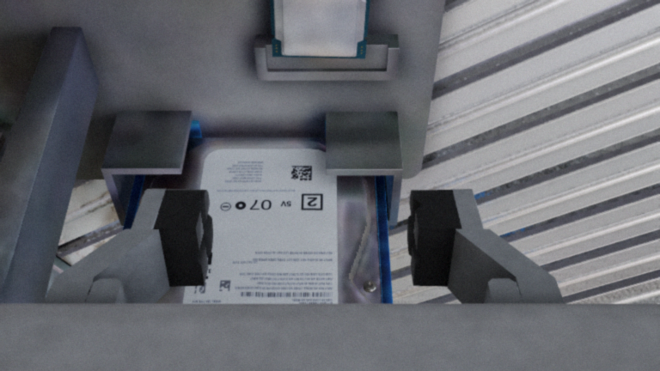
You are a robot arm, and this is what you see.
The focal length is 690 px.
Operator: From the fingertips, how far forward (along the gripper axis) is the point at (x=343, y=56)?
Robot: 11.6cm.
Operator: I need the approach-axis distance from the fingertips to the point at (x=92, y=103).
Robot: 11.6cm.
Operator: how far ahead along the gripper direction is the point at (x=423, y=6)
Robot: 12.3cm.
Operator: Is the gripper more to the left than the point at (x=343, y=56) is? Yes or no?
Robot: Yes.
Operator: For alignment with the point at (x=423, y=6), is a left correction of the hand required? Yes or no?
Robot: No.
